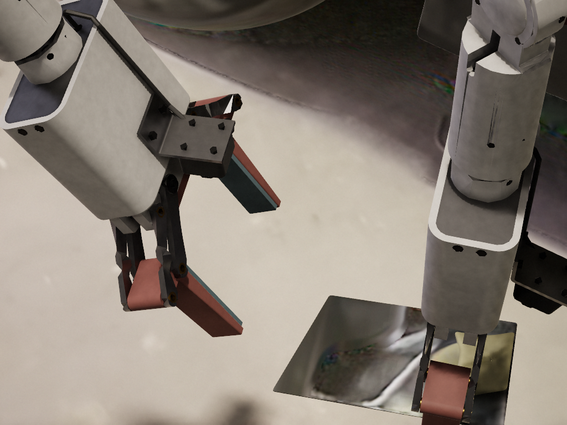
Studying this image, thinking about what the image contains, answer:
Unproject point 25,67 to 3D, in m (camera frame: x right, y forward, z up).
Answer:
(-0.126, 0.732, 0.071)

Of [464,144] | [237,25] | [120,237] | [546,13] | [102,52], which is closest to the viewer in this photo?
[546,13]

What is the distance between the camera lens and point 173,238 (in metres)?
0.788

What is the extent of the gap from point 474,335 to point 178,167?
182 mm

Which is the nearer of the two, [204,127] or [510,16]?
[510,16]

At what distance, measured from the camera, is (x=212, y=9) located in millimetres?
1273

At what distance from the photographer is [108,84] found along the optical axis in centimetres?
74.8

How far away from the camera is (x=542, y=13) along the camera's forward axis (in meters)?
0.599

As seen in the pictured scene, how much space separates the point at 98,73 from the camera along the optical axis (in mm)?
742

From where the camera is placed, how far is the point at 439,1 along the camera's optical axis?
3.560 feet

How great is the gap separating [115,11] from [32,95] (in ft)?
0.205

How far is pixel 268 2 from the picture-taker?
122.4cm

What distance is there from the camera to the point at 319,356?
884 millimetres

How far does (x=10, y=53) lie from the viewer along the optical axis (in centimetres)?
72.0

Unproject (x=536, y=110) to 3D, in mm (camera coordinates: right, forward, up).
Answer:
(112, 662, 45)

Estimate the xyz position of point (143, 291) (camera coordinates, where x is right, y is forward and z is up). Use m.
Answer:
(-0.074, 0.788, -0.042)

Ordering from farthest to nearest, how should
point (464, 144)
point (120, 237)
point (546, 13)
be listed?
point (120, 237) → point (464, 144) → point (546, 13)

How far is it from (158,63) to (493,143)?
203mm

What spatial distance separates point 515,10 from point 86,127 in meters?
0.231

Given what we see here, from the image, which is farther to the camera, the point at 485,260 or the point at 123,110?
the point at 123,110

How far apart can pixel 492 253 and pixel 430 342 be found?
0.351ft

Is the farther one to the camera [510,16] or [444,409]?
[444,409]

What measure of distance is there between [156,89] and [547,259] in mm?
222
